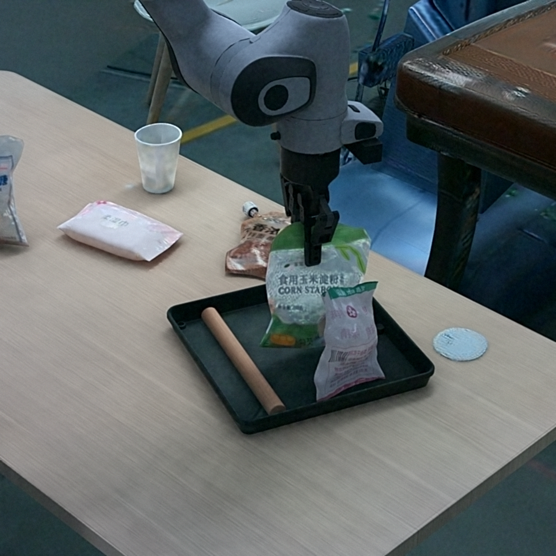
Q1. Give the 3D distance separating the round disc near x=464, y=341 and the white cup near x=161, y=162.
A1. 61 cm

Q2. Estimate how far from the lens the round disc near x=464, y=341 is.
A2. 201 cm

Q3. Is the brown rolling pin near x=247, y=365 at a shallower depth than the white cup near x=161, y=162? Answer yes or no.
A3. yes

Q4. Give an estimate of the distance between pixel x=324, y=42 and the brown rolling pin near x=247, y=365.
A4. 46 cm

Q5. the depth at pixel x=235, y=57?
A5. 167 cm

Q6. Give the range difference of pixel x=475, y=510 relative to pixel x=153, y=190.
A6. 43 cm

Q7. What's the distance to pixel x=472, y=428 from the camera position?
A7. 185 cm

